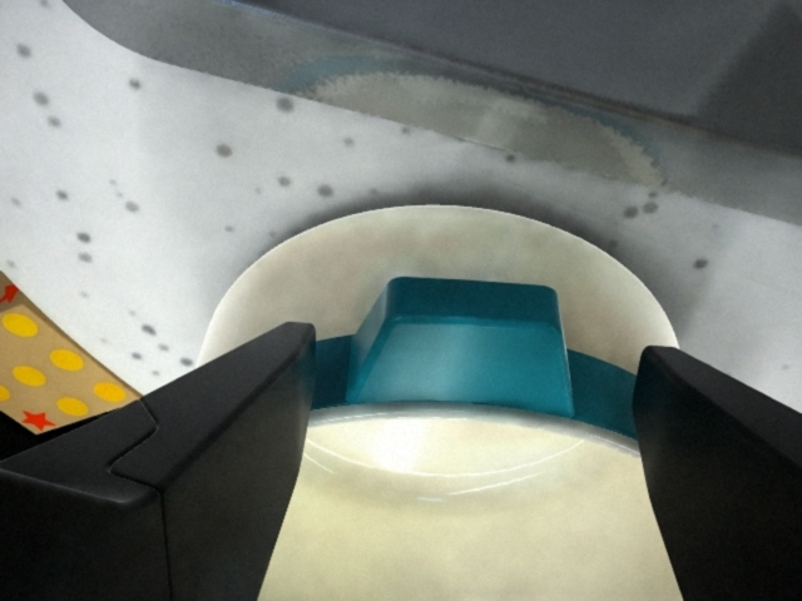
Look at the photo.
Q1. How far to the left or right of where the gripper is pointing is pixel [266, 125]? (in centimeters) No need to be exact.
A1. left: 4 centimeters

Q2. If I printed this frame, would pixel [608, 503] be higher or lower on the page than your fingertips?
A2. lower

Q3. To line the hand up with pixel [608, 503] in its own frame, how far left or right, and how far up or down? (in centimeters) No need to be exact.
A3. right: 4 centimeters, then down: 8 centimeters

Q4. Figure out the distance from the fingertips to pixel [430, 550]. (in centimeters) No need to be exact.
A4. 14 centimeters

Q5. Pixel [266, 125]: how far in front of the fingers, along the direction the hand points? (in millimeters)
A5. 58 millimeters

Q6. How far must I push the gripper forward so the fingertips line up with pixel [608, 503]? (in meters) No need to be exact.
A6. 0.08 meters

